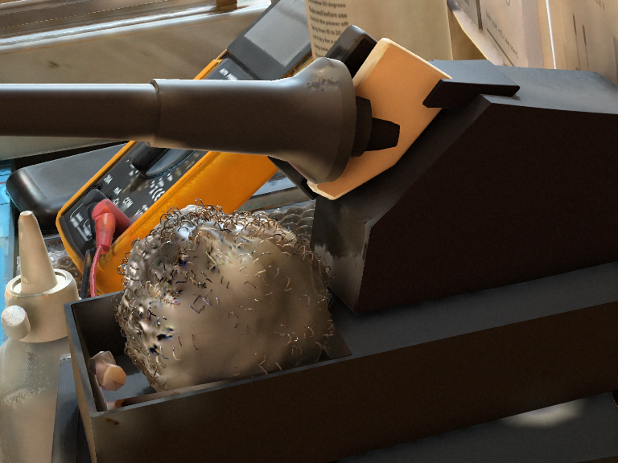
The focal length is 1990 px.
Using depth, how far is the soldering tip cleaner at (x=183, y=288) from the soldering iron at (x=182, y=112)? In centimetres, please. about 4.4 cm
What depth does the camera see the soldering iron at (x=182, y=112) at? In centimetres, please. about 48.5 cm
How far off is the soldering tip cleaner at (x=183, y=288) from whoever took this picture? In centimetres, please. about 49.1 cm
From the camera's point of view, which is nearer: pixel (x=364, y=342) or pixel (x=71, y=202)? pixel (x=364, y=342)
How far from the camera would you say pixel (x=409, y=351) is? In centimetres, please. about 49.3 cm
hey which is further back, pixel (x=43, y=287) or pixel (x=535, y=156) pixel (x=43, y=287)
